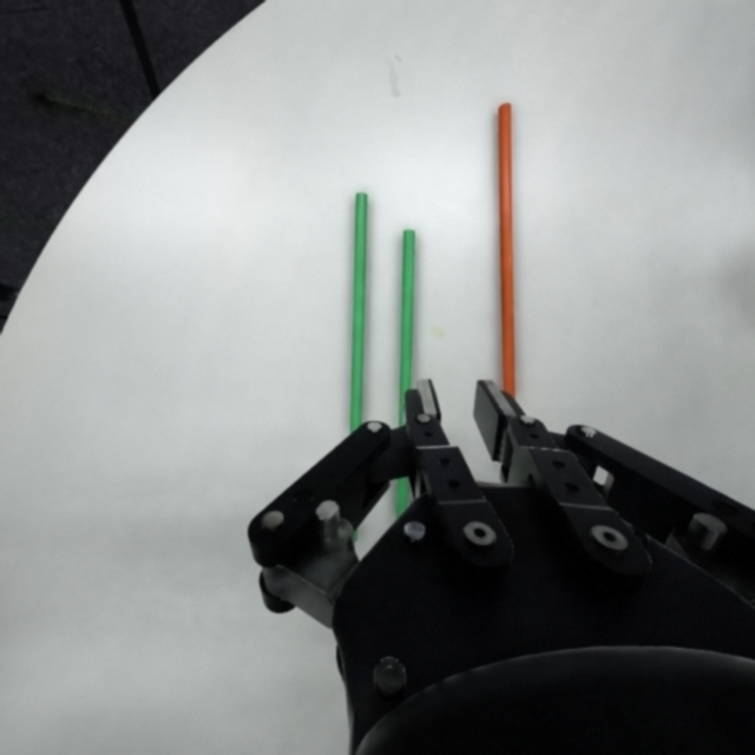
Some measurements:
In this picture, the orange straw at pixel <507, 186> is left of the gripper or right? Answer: right
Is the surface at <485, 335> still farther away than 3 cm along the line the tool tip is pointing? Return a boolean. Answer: true
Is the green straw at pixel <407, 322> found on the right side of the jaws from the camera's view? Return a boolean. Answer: false
